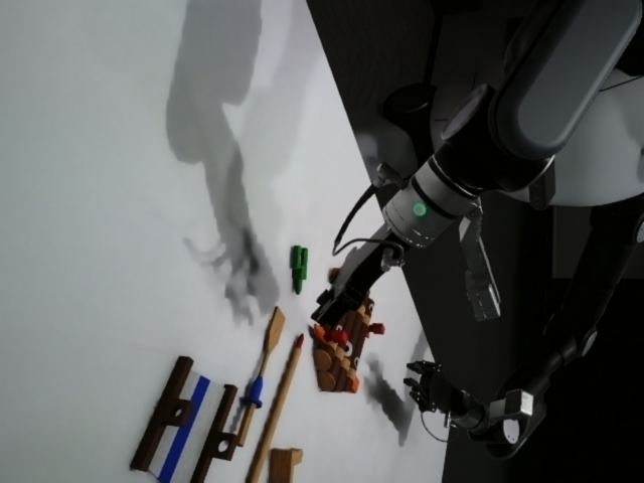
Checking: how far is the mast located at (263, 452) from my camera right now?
63.1 cm.
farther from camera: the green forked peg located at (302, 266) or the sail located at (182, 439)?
The green forked peg.
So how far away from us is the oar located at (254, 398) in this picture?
60.0 cm.
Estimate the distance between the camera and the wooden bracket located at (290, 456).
65.4 cm.
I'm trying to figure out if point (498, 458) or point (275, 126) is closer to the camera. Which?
Point (275, 126).
